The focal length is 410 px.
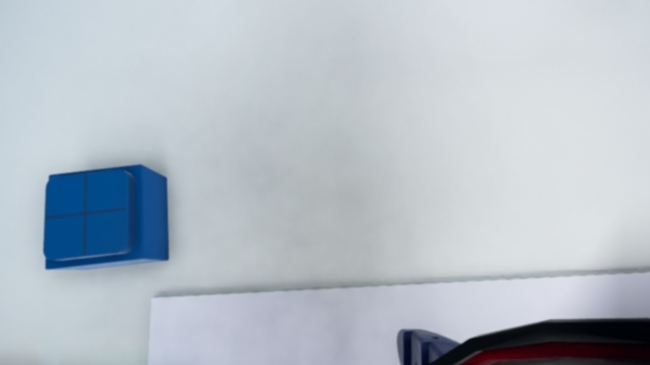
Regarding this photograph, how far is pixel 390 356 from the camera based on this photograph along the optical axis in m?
0.135

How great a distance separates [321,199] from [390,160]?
0.029m

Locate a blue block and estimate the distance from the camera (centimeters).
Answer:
(101, 225), 12.5 centimeters

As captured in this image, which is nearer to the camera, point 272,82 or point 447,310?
point 447,310

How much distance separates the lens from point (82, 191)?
0.128 m

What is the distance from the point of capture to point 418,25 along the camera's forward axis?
16.2cm

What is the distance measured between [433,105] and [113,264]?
4.95 inches

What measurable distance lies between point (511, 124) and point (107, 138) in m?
0.154

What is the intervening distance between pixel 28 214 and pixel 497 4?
0.198 meters

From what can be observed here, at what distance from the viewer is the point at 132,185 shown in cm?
13.0

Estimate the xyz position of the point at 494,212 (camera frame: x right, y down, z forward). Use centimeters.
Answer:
(6.1, 1.1, 14.6)

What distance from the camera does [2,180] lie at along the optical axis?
15.6 cm

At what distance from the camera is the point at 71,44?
0.547 feet

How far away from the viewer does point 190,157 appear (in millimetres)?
154

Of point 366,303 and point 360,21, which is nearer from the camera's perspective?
point 366,303

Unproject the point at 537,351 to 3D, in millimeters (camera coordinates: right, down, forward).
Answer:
(11, 9, 21)

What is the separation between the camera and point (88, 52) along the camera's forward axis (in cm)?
16.6
